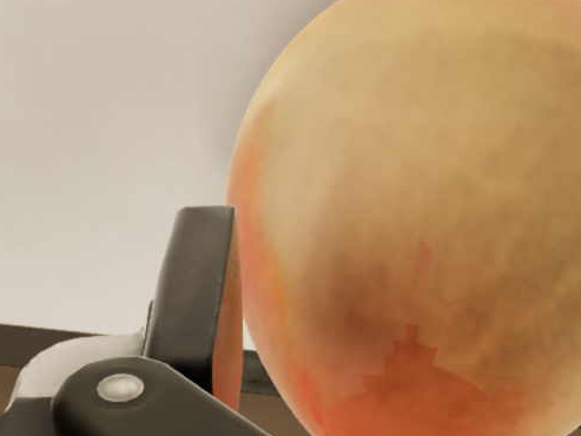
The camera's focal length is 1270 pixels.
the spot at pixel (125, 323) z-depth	281 millimeters
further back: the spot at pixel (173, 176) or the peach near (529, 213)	the spot at pixel (173, 176)
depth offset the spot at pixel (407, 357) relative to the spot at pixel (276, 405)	-320 millimeters
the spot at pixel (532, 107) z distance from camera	166 millimeters
